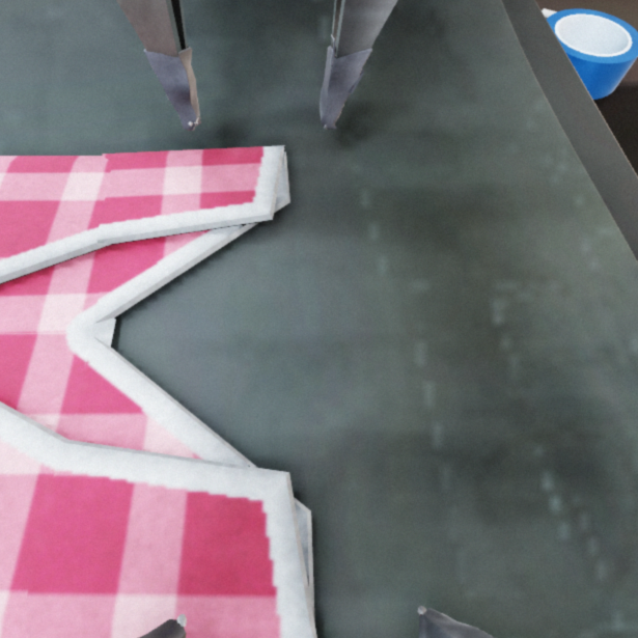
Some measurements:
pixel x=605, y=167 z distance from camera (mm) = 203
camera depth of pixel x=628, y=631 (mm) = 132
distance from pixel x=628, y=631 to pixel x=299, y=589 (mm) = 82
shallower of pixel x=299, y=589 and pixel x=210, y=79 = pixel x=299, y=589
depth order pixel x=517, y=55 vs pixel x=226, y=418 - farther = pixel x=517, y=55
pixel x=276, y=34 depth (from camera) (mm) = 231
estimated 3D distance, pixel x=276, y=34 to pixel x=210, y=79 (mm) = 50
